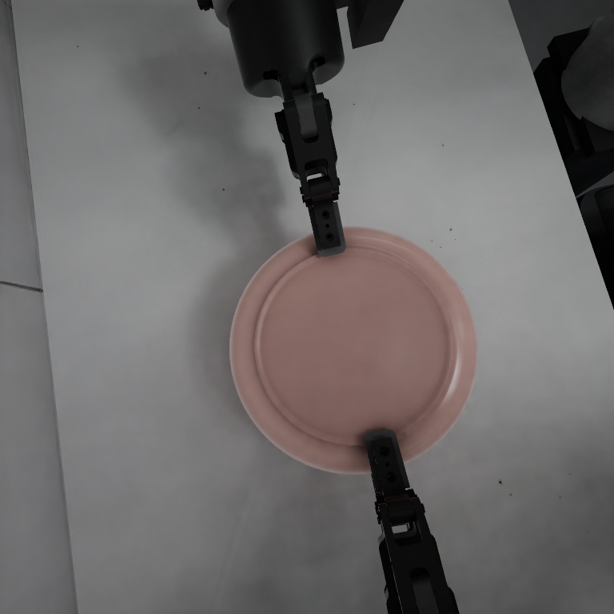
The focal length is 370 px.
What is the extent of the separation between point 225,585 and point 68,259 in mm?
387

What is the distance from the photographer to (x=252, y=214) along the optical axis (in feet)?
1.342

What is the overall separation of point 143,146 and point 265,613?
1.692 feet

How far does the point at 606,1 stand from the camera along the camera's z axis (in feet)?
3.938

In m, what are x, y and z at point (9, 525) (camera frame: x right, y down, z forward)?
(-0.262, 0.192, 0.321)

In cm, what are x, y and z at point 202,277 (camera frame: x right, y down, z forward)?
(-11.5, -3.2, 40.4)

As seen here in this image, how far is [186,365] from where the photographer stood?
0.393 m

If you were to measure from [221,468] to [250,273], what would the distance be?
20.6cm

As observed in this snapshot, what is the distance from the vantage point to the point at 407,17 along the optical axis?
425mm

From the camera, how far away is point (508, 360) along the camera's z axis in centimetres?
36.6

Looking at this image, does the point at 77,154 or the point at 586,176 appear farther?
the point at 586,176

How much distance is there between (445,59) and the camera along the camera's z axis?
41.4 cm

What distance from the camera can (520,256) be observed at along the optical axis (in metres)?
0.379

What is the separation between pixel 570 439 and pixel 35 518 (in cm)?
51.7

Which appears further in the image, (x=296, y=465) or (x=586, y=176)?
(x=586, y=176)

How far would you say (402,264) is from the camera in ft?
0.912

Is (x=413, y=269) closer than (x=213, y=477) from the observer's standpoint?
Yes
